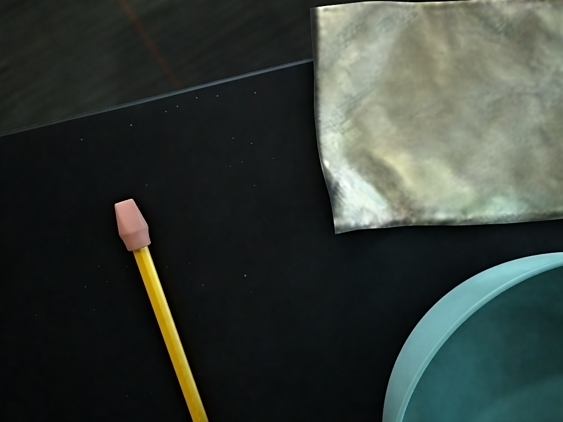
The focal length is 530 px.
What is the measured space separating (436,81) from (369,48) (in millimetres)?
36

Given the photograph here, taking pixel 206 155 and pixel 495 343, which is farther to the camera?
pixel 495 343

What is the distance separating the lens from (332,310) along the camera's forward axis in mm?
272

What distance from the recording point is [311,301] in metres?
0.270

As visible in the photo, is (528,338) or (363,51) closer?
(363,51)

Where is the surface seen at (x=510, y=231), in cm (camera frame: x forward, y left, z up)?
(27.4, -11.8, -1.1)

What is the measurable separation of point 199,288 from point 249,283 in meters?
0.025

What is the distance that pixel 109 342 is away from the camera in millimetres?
264

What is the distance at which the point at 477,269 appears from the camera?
0.903ft

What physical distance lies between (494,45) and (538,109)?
3.8cm

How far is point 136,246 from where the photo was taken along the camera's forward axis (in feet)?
0.812

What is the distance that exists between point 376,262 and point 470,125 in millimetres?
82

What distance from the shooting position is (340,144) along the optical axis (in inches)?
10.13

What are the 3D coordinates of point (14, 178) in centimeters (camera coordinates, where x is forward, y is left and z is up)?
(25.1, 12.6, 1.5)

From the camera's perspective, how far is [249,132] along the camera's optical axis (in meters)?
0.257

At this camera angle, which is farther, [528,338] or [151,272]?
[528,338]

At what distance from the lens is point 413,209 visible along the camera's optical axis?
0.262 m

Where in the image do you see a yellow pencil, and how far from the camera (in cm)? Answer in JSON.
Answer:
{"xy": [134, 226], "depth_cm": 24.6}
